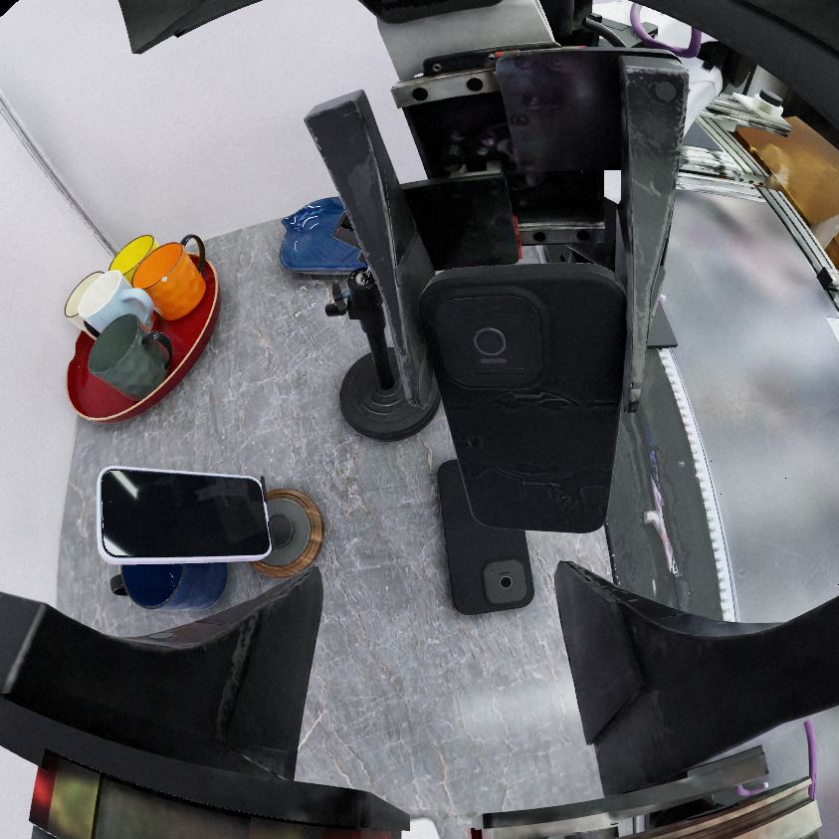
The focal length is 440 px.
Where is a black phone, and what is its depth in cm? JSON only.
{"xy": [549, 461], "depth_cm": 19.8}
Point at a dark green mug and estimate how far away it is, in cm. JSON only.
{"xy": [132, 369], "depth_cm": 44.1}
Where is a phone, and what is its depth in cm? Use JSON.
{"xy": [192, 519], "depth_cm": 30.9}
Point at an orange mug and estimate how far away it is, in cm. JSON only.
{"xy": [166, 263], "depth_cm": 51.4}
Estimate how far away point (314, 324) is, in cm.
51.8
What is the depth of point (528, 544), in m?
0.417
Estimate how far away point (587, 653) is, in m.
0.114
